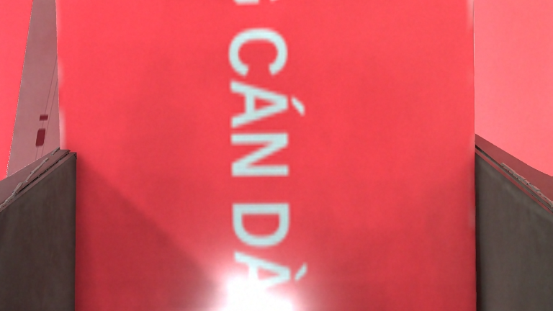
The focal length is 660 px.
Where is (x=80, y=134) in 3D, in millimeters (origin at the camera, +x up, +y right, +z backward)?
(4, -38, -130)

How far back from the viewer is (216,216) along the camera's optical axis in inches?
5.05

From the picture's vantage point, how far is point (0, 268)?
0.100 m

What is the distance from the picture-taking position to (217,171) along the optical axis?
128 millimetres

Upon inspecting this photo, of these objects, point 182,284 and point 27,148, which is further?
point 27,148

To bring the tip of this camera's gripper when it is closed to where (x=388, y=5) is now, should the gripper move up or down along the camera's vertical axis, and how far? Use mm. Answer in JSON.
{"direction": "up", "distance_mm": 20}

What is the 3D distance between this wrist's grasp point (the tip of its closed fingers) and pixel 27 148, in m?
0.155

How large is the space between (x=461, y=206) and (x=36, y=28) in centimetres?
19.0

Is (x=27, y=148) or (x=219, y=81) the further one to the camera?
(x=27, y=148)

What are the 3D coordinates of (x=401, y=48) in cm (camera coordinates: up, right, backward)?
(2.0, 2.3, -12.4)

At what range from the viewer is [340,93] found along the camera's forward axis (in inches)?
4.93

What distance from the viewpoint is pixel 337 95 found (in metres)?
0.125

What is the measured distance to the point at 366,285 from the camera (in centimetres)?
12.6

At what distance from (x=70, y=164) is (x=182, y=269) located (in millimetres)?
30

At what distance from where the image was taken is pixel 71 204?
0.421ft

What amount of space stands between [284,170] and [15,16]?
0.166 metres

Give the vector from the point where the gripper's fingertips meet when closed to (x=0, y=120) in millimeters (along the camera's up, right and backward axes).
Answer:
(6, -103, -107)

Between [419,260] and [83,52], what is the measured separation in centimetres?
7.6

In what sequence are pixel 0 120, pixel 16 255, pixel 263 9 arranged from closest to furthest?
pixel 16 255 → pixel 263 9 → pixel 0 120

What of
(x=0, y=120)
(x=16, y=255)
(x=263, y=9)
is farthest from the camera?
(x=0, y=120)

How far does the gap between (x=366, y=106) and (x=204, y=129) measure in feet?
0.102

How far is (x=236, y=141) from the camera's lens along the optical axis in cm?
12.7

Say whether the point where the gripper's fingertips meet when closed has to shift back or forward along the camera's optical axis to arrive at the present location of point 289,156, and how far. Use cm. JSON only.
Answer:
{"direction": "back", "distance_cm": 1.9}

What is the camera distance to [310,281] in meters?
0.127

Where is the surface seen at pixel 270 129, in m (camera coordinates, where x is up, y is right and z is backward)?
(0.005, -0.001, -0.127)

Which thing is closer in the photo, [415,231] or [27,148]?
[415,231]
